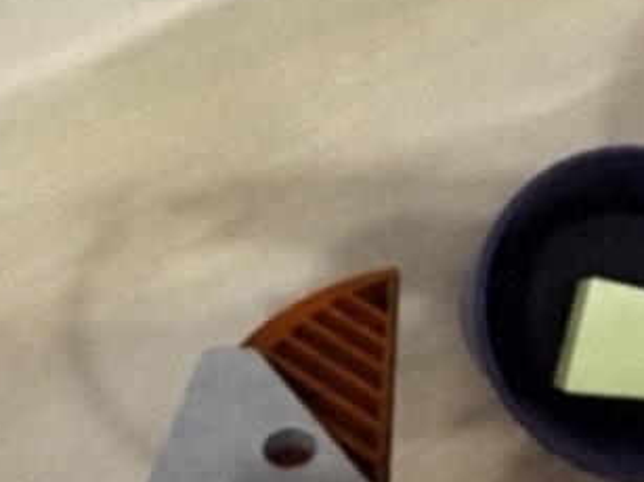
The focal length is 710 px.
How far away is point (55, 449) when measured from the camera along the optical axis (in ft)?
0.82

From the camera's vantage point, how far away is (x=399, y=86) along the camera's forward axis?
0.830 feet

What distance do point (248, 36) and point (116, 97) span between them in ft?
0.17

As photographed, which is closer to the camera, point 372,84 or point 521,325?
point 521,325

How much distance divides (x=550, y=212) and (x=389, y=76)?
78 millimetres

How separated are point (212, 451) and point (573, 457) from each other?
73 mm

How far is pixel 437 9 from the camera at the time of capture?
255mm

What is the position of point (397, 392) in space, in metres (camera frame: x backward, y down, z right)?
(-0.242, 0.050, 0.026)

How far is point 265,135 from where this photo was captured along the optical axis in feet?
0.84

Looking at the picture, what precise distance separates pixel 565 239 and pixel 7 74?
0.21m

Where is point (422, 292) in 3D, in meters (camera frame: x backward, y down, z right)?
(-0.245, 0.017, 0.035)

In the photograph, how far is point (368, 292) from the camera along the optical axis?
18.4 cm

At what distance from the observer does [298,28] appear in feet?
0.85

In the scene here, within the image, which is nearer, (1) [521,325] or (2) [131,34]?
(1) [521,325]

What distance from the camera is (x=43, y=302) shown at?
0.844 ft

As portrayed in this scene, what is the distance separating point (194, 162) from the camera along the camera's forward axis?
0.844ft
